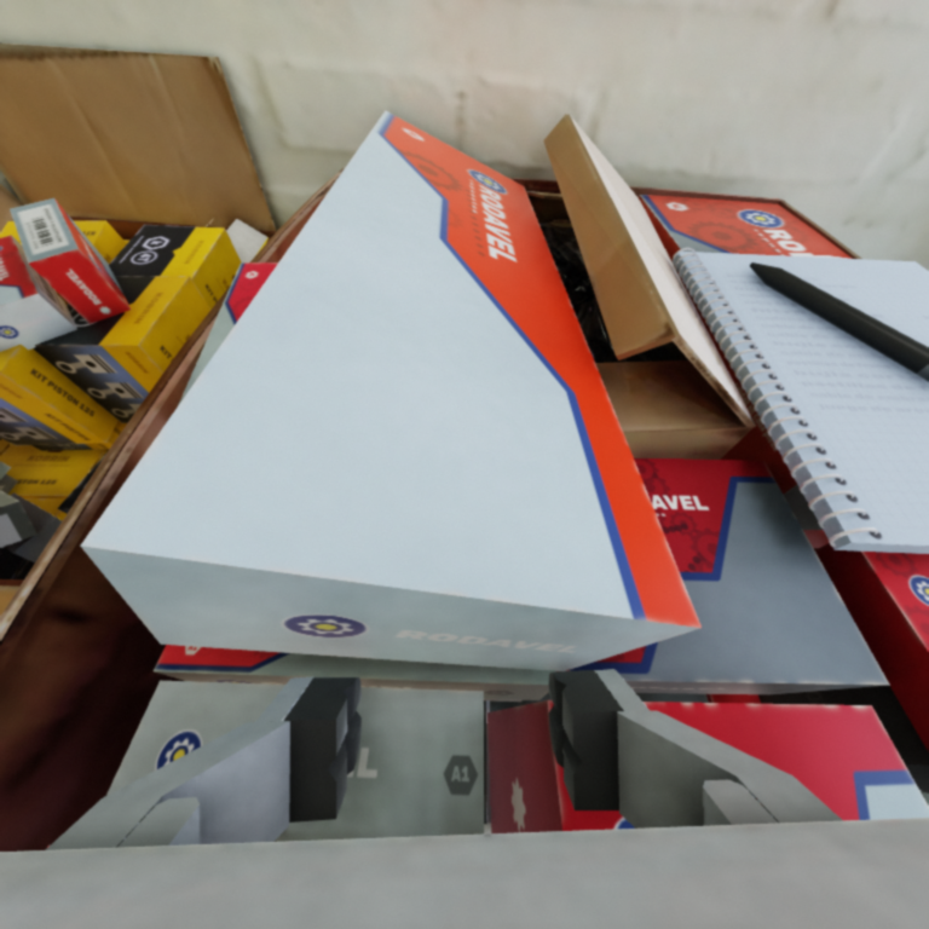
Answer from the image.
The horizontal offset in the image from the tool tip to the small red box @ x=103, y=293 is 210 mm left.
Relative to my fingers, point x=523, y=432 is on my right.
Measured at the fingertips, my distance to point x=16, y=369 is 299 mm.
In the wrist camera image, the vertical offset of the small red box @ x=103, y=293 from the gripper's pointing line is 161 mm up.
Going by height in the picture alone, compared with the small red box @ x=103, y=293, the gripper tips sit lower.
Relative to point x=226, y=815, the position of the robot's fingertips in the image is higher.
